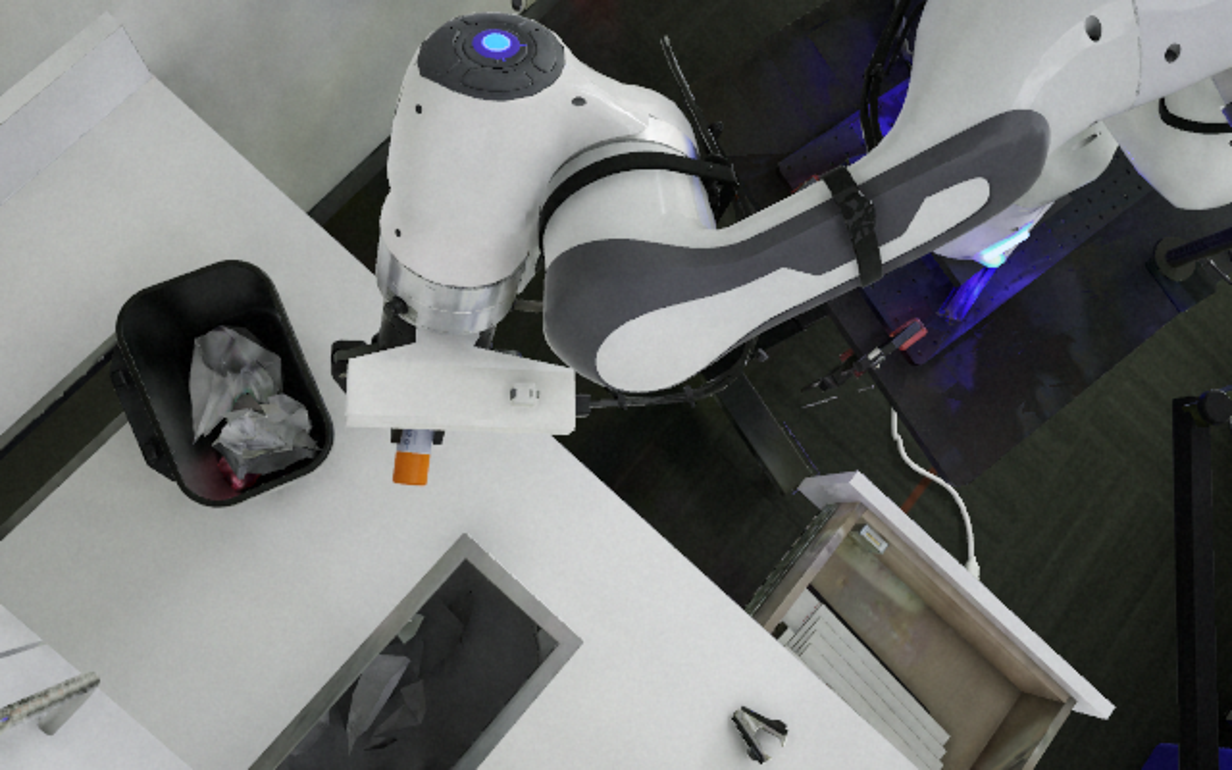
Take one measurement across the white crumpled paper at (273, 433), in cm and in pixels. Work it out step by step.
Real span ≈ 8.3 cm
Edge pixels: (221, 452), (311, 420)
Apparent span = √((311 − 221)² + (452 − 420)²) = 96 px
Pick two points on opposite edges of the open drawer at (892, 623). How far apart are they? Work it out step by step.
Real span ≈ 38.1 cm
Edge pixels: (799, 538), (1040, 758)
Apparent span = √((1040 − 799)² + (758 − 538)²) = 326 px
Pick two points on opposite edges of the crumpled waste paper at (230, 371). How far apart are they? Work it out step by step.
Real span ≈ 8.9 cm
Edge pixels: (190, 392), (273, 350)
Apparent span = √((273 − 190)² + (392 − 350)²) = 93 px
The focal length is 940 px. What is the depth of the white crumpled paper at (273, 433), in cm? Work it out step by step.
Distance from the camera = focal length × real span / apparent span = 940 × 8.3 / 96 = 81.3 cm
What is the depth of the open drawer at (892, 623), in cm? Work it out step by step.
Distance from the camera = focal length × real span / apparent span = 940 × 38.1 / 326 = 109.9 cm
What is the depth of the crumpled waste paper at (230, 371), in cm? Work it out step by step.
Distance from the camera = focal length × real span / apparent span = 940 × 8.9 / 93 = 90.0 cm
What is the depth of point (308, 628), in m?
0.902
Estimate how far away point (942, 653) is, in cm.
119.4
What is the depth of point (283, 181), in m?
1.512
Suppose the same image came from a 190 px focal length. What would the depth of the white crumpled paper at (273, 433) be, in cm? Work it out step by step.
Distance from the camera = focal length × real span / apparent span = 190 × 8.3 / 96 = 16.4 cm
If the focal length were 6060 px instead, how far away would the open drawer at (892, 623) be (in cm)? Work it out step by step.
Distance from the camera = focal length × real span / apparent span = 6060 × 38.1 / 326 = 708.2 cm
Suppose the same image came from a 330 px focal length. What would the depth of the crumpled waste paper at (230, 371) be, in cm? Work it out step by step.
Distance from the camera = focal length × real span / apparent span = 330 × 8.9 / 93 = 31.6 cm
